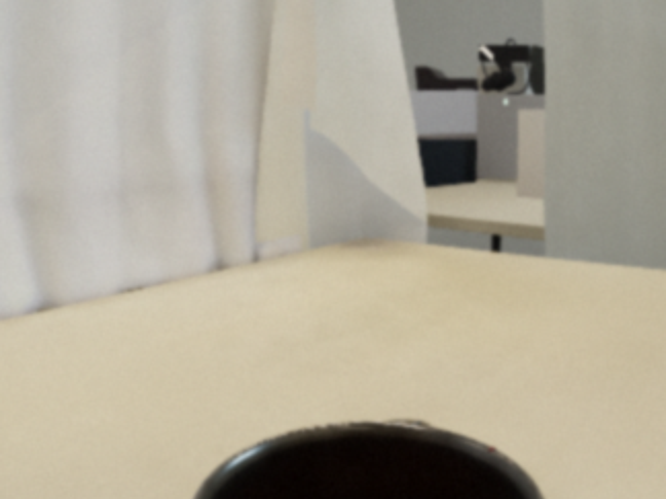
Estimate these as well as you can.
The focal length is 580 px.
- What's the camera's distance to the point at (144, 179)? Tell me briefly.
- Looks like 626 mm.
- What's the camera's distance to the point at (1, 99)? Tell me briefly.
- Looks like 484 mm.
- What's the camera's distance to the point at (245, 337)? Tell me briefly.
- Looks like 473 mm.
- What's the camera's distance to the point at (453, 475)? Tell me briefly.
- Looks like 157 mm.
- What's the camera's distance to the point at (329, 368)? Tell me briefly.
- Looks like 408 mm.
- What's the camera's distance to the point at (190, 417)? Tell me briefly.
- Looks like 333 mm.
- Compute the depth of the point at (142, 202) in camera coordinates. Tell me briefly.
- 627 mm from the camera.
